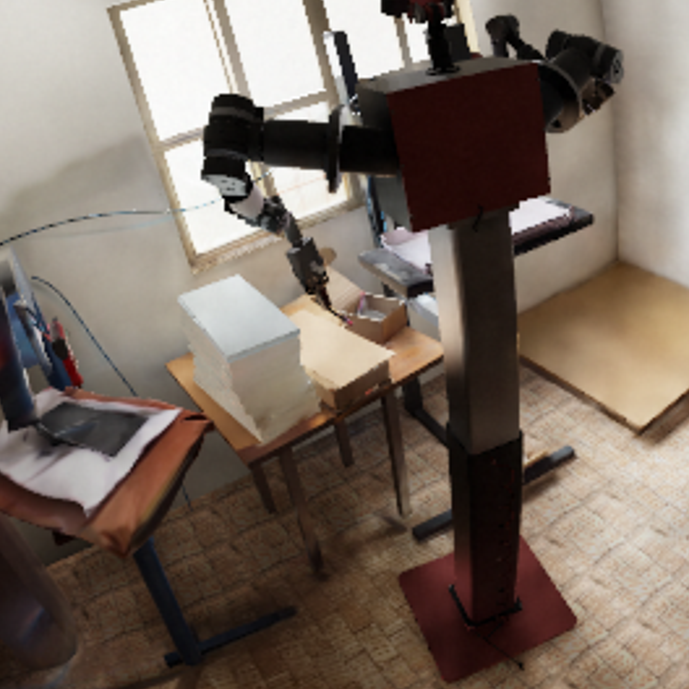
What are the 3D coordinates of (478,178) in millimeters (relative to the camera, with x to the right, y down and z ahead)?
(256, -305, 1135)

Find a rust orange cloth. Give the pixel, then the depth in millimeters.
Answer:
[147, 491], 1274 millimeters

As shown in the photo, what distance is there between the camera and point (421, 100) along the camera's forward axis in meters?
1.03

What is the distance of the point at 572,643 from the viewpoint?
1.75 metres

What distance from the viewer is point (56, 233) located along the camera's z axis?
1.90 meters

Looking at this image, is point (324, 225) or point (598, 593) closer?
point (598, 593)

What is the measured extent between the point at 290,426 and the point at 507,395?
2.031ft

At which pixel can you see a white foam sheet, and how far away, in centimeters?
[233,332], 156.8 centimeters

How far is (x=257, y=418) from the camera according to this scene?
65.12 inches

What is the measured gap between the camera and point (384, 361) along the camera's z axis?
1.80 metres

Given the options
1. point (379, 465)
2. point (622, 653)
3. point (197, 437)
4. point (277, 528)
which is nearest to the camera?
point (197, 437)

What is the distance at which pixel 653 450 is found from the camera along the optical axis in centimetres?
237.2

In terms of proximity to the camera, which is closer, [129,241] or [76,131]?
[76,131]

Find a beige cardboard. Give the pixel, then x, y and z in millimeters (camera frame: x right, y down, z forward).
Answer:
(332,351), at (-35, 19, 1879)

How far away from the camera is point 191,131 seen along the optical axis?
82.10 inches

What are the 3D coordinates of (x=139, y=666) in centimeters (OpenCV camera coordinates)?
(-67.2, 112.7, 190.2)

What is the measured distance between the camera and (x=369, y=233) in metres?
2.56

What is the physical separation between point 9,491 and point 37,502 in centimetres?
10.7

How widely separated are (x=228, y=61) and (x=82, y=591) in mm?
2097

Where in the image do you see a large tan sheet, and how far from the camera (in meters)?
[645,356], 2.756 meters

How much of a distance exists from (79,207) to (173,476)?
108.0 centimetres
